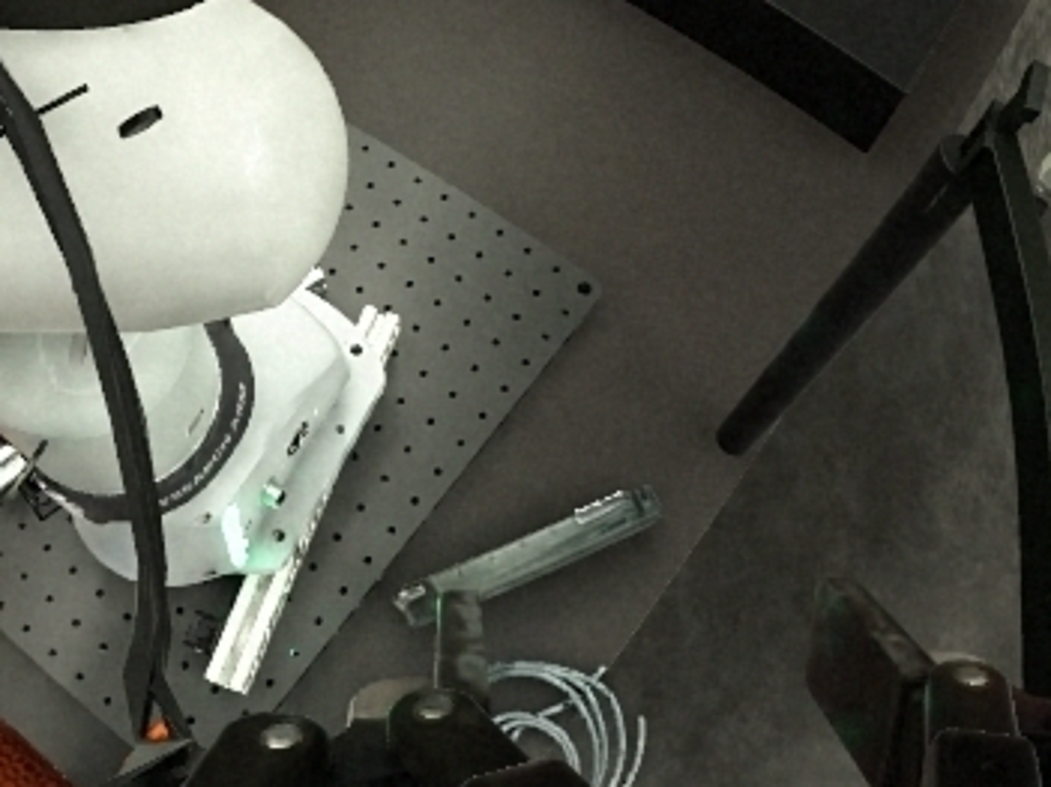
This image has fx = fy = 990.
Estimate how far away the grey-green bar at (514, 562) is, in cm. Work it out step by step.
Physical span ~ 17.8 cm
Opposite edges: (404, 611), (657, 499)
Span in pixels = sqrt((657 - 404)**2 + (611 - 499)**2) = 277 px
Distance = focal length * physical span / span in pixels = 990 * 17.8 / 277 = 63.6 cm
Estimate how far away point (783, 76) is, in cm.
75.6
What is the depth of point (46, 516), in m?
0.641
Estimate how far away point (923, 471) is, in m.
1.490
